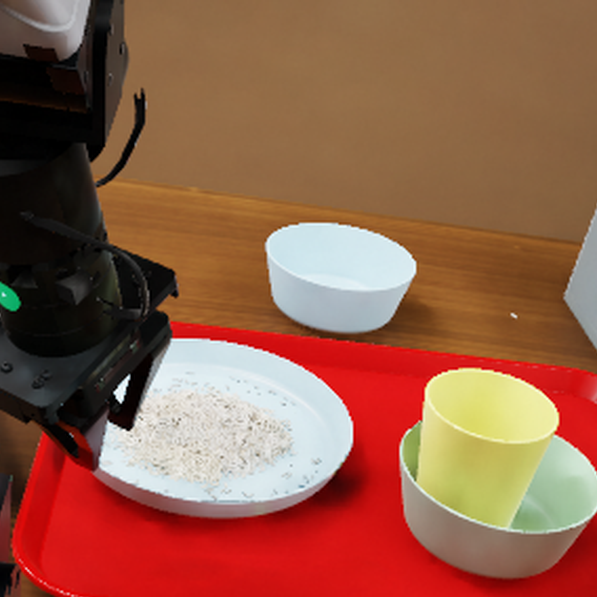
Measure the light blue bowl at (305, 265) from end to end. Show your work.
Real size ≈ 11.5 cm
Edges: (271, 278), (411, 278)
Apparent size = 411 - 271 = 140 px
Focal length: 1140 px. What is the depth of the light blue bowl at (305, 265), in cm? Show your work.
Distance from the camera = focal length × real size / apparent size = 1140 × 11.5 / 140 = 93.6 cm
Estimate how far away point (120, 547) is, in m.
0.631
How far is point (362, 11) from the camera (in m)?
1.010
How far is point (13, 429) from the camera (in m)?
0.719
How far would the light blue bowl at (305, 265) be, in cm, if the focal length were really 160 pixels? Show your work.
Distance from the camera = focal length × real size / apparent size = 160 × 11.5 / 140 = 13.1 cm
